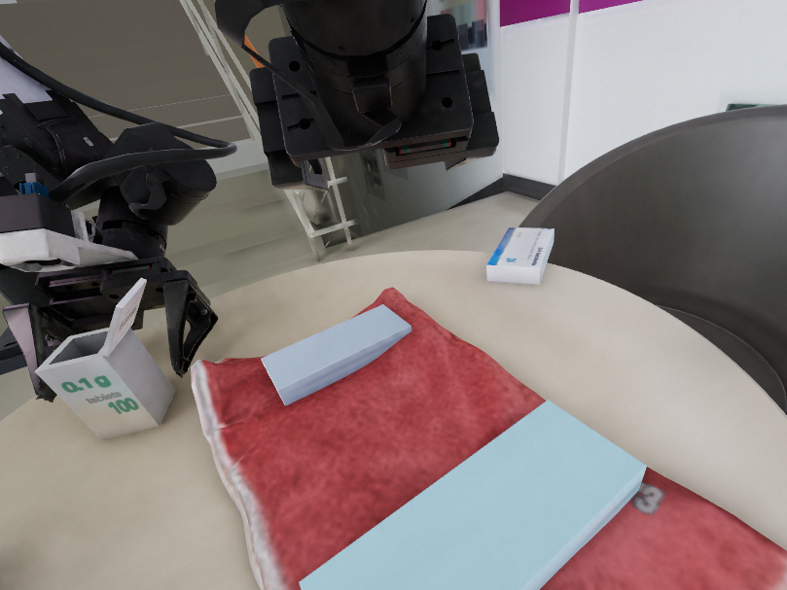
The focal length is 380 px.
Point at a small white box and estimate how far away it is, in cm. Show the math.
Location: (86, 378)
Endpoints: (94, 330), (164, 415)
Apparent size = √((164 − 94)² + (415 − 330)²) = 110 px
True size ≈ 8.1 cm
Depth = focal length × true size / apparent size = 380 × 8.1 / 110 = 28.0 cm
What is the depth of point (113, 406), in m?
0.278
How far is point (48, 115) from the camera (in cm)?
33.0
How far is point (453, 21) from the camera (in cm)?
20.2
